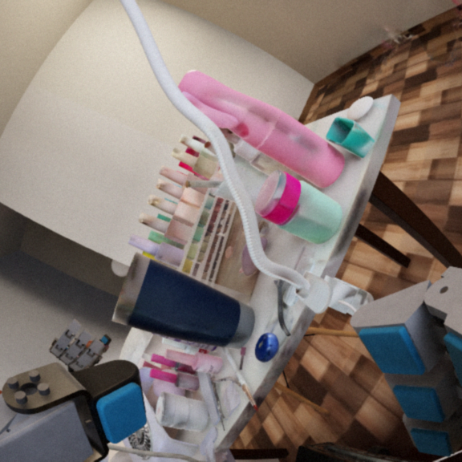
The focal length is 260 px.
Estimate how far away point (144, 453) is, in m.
0.210
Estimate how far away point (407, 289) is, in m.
0.076
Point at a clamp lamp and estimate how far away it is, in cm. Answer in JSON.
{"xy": [305, 289], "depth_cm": 22.2}
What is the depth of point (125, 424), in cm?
6.5
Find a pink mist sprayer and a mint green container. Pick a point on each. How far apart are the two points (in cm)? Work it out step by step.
Pink mist sprayer: at (260, 120), depth ≈ 25.0 cm
Mint green container: at (300, 212), depth ≈ 23.7 cm
Difference in the image plane ≈ 10.2 cm
Depth difference = 25.0 − 23.7 = 1.3 cm
Total distance = √(difference in the image plane² + depth difference²) = √(10.2² + 1.3²) = 10.3 cm
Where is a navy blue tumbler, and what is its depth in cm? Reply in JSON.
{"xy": [216, 312], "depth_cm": 29.6}
